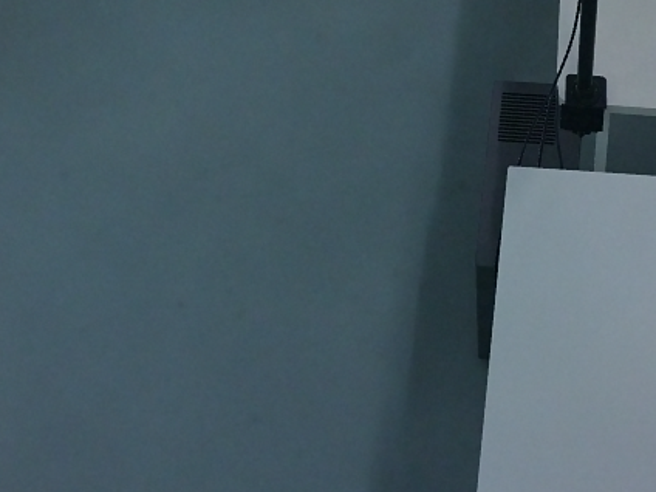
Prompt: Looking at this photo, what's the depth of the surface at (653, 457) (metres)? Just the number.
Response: 3.17

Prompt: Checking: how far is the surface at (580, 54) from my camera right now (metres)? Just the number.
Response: 3.39

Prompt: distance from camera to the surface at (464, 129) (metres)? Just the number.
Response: 4.37

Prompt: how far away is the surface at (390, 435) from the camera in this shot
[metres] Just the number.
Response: 4.04

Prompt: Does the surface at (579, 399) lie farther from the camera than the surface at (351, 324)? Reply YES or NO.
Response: NO

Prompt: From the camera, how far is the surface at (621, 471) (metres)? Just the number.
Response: 3.16

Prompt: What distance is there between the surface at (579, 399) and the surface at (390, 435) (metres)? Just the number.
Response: 0.87

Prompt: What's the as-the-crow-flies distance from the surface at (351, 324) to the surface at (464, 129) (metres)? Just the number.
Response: 0.53

